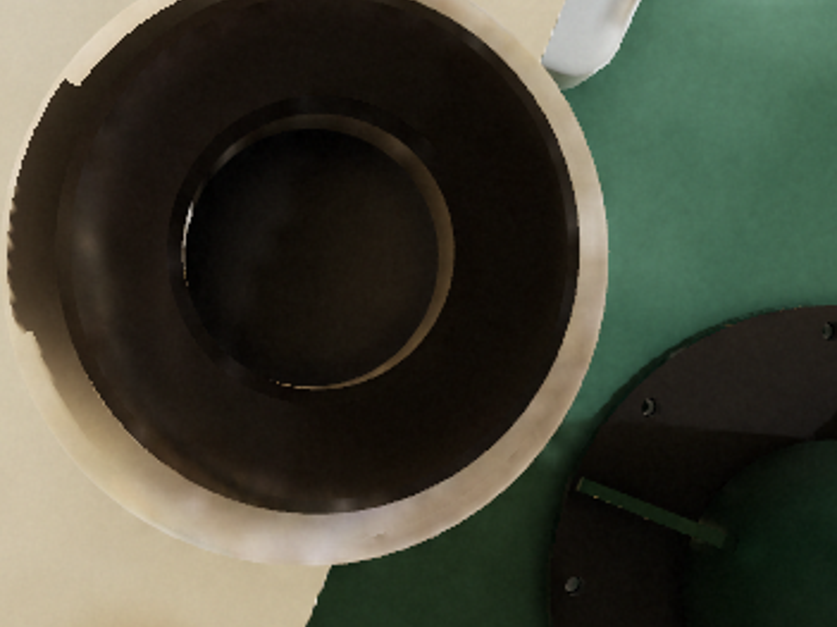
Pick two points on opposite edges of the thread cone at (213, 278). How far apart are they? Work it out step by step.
True size ≈ 4.3 cm
Opposite edges: (0, 278), (607, 278)
Size in the image = 607 − 0 = 607 px
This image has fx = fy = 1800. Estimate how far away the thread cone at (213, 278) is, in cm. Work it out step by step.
Distance = focal length × true size ÷ size in the image = 1800 × 4.3 ÷ 607 = 12.8 cm
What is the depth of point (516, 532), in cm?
81.8
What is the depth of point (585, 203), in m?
0.127
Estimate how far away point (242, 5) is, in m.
0.112
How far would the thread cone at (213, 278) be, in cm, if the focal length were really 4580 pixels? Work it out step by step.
Distance = focal length × true size ÷ size in the image = 4580 × 4.3 ÷ 607 = 32.4 cm
